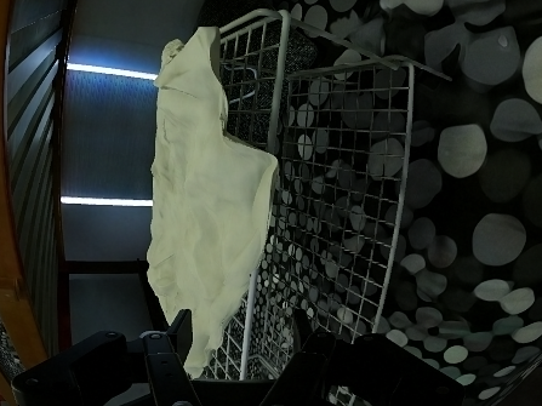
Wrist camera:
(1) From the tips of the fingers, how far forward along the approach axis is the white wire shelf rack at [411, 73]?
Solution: 15.4 centimeters.
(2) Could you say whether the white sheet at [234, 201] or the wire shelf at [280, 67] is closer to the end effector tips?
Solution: Should be the white sheet.
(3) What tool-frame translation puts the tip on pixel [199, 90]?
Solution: That's 3.3 centimeters left, 14.9 centimeters up and 5.0 centimeters forward.
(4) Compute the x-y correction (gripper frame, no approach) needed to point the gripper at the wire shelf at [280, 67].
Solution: The in-plane displacement from the gripper axis to the wire shelf at [280, 67] amounts to 2.7 centimeters right and 17.1 centimeters up.
